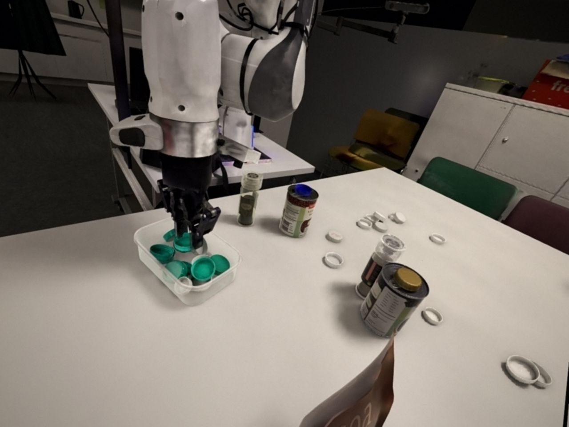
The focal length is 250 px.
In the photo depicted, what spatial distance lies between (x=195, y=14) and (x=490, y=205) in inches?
67.59

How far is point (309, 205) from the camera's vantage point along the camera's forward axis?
0.571 m

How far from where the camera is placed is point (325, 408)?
0.515ft

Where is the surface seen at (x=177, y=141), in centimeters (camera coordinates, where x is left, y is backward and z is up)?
(13.4, -31.6, 9.1)

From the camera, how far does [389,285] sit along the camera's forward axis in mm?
388

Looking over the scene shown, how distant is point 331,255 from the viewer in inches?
22.94

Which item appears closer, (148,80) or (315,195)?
(148,80)

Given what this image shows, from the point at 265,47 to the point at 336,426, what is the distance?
0.404 meters

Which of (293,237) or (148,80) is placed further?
(293,237)

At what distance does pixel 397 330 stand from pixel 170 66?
1.628 feet

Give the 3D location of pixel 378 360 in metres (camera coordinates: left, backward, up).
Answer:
(-0.076, -0.204, -0.119)

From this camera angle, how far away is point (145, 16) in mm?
260

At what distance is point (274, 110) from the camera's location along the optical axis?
34.8cm

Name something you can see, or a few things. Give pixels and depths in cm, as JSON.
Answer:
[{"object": "dark brown pouch", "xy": [349, 401], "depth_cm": 15.1}, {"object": "tin can", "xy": [299, 207], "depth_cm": 57.1}]

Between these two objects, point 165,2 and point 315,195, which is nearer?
point 165,2

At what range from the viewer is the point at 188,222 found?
0.409 metres

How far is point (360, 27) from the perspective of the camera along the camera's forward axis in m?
1.139

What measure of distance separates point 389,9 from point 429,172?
0.944 metres
